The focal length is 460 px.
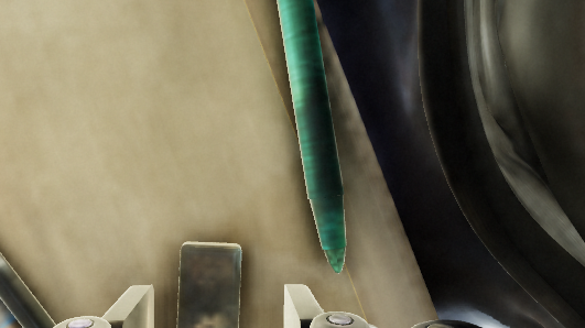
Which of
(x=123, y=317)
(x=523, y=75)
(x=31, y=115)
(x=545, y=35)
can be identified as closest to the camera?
(x=123, y=317)

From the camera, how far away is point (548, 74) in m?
0.178

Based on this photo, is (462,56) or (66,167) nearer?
(462,56)

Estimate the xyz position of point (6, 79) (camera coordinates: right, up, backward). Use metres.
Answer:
(-0.095, 0.028, -0.142)

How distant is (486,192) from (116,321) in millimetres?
95

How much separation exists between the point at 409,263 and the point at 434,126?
62 mm

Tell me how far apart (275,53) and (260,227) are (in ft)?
0.192

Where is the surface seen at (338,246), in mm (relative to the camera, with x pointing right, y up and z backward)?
(14, -26, -146)

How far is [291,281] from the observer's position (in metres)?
0.154

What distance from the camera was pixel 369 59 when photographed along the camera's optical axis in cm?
19.6

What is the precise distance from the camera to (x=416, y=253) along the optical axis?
0.225 meters

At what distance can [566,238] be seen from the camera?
0.139 metres

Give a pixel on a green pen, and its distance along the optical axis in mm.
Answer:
(315, 111), 145 mm

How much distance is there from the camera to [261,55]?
0.502ft

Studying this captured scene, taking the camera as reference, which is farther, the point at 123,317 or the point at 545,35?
the point at 545,35

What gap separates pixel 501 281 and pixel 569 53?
0.081 metres

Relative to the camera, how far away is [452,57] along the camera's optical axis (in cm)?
11.2

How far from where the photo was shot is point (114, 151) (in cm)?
14.7
